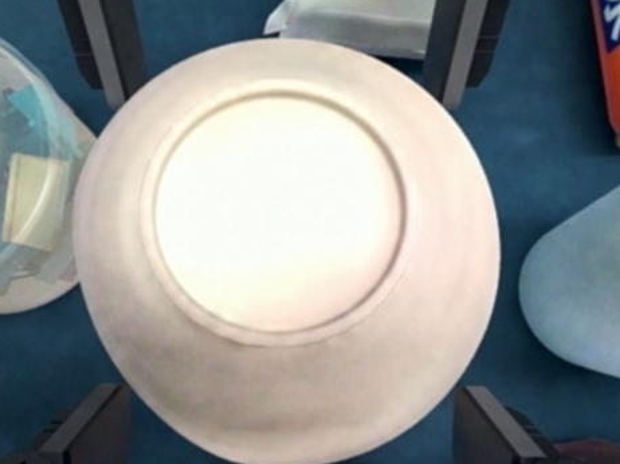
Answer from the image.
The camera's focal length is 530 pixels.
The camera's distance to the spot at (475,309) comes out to 11 centimetres.
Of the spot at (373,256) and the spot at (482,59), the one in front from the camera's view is the spot at (373,256).
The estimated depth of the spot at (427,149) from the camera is 11 centimetres.
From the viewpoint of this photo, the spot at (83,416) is 12 centimetres away.
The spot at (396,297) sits 10 centimetres from the camera.
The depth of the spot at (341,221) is 10 centimetres.
